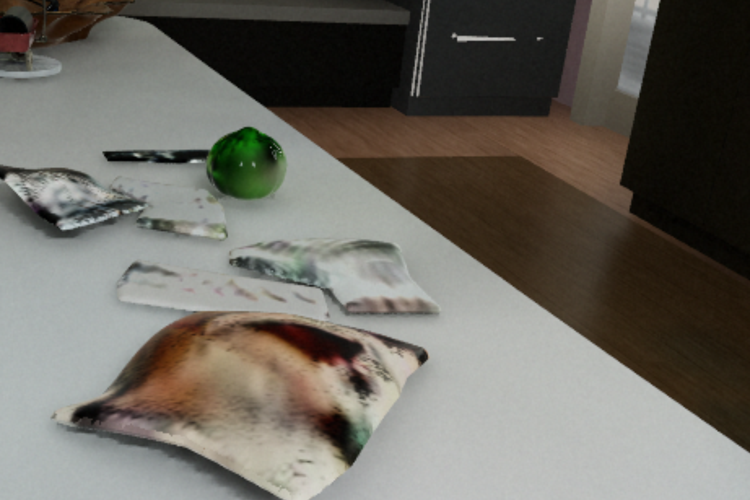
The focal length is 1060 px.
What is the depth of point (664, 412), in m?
0.569
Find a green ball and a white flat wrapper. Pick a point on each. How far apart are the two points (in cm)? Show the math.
Green ball: pixel (249, 176), depth ≈ 81.1 cm
White flat wrapper: pixel (368, 276), depth ≈ 68.5 cm
Difference across the image ≈ 11.9 cm
Depth difference = 81.1 - 68.5 = 12.6 cm
Distance = √(difference across the image² + depth difference²) = √(11.9² + 12.6²) = 17.3 cm
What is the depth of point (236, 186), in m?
0.817
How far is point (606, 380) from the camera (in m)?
0.599
